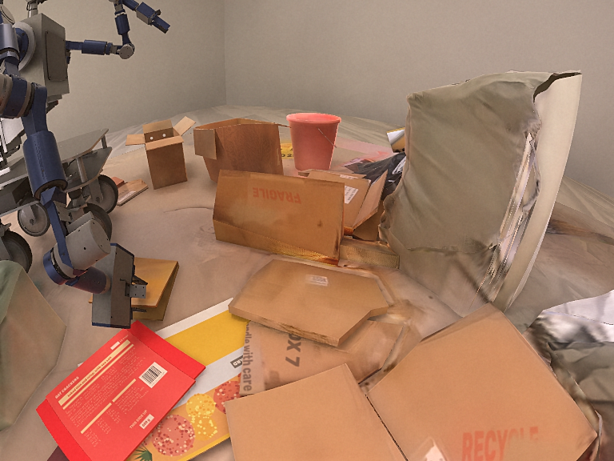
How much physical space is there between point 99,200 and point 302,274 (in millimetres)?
893

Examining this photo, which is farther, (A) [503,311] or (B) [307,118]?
(B) [307,118]

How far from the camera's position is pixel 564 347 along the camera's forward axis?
388 mm

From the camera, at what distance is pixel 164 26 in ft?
2.93

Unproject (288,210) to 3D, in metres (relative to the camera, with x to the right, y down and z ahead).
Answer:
(-0.053, -0.057, 0.779)

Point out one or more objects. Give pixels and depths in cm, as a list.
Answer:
- flat brown carton [310, 310]: 58.6 cm
- big grey sack [524, 121]: 35.8 cm
- red flattened carton [109, 407]: 33.9 cm

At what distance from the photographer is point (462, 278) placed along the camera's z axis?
1.877ft

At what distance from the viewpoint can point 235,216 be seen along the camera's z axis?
814mm

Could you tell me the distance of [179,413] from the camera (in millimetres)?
376

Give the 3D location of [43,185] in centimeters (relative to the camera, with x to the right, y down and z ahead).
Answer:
(-35.6, -6.1, 25.5)

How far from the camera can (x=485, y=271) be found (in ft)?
1.70

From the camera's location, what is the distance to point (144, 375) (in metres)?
0.42

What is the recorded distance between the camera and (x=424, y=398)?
1.336 feet

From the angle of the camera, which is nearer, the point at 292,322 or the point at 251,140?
the point at 292,322

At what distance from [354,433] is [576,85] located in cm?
71.9

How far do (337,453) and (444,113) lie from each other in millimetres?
661

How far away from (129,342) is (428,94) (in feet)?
2.77

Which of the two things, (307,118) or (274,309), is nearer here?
(274,309)
